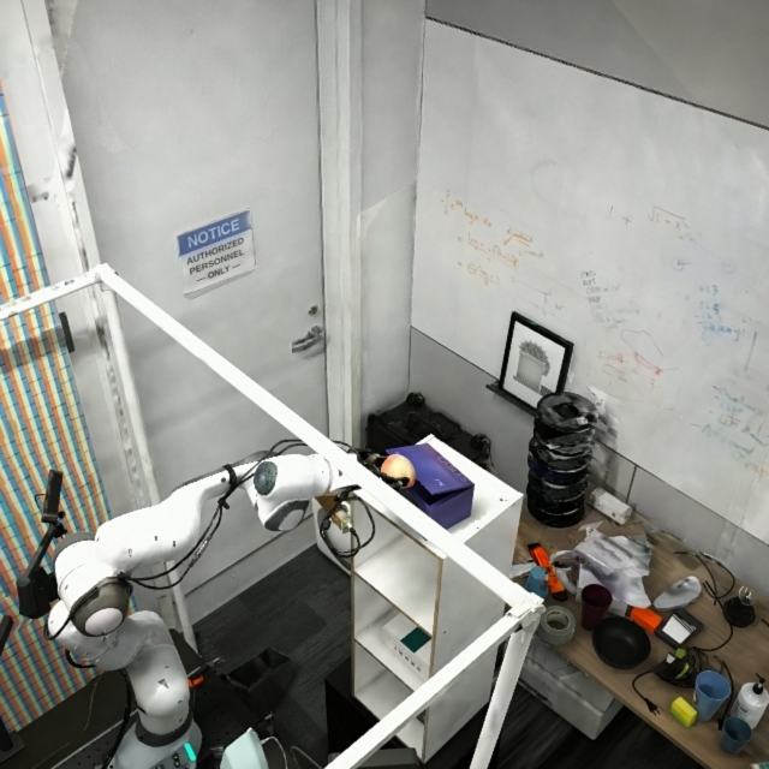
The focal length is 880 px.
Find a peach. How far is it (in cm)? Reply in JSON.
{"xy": [392, 465], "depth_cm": 191.3}
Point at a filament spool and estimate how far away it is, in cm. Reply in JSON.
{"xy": [552, 505], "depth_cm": 296.6}
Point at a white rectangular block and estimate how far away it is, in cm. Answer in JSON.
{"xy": [608, 502], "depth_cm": 301.1}
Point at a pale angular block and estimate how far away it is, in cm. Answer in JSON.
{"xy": [246, 746], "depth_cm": 195.1}
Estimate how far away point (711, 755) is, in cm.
236.1
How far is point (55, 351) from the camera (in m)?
2.36
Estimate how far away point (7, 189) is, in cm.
205.6
